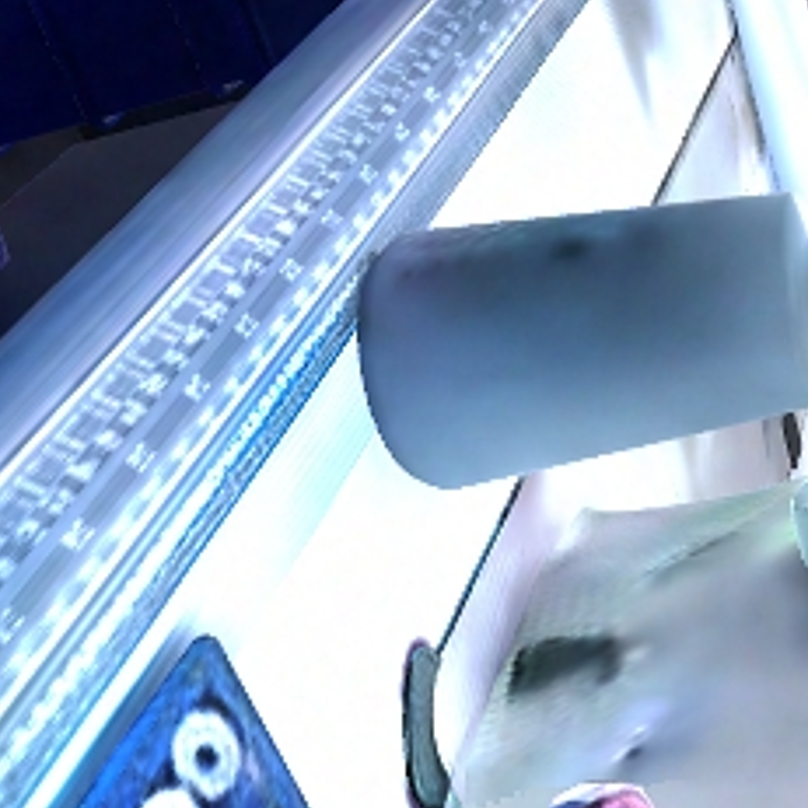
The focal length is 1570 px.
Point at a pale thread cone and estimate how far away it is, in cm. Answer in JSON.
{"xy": [473, 320], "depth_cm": 35.2}
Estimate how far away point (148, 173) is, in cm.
40.8
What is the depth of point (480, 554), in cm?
42.0
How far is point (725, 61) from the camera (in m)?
0.681
